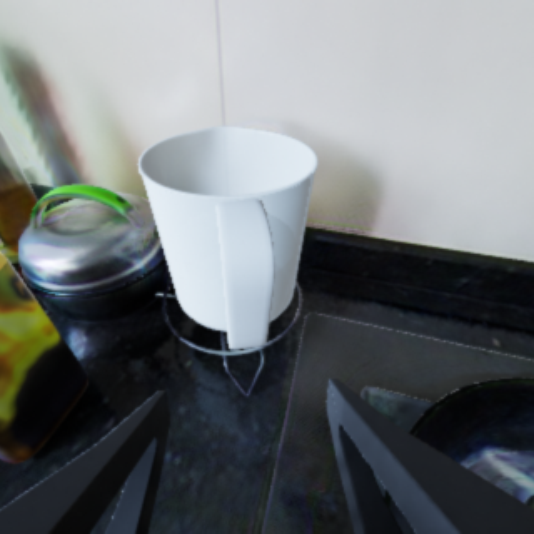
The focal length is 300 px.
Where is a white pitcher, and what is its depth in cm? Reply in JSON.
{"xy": [237, 259], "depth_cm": 14.5}
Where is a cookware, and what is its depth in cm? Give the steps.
Position in the image: (79, 256)
Edge pixels: (91, 185), (91, 293)
Size in pixels = 293 - 185 = 108 px
Actual size ≈ 9.7 cm
Depth = focal length × actual size / size in pixels = 300 × 9.7 / 108 = 26.9 cm
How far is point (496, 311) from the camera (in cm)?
32.5
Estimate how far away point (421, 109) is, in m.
0.25
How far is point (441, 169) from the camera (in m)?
0.28
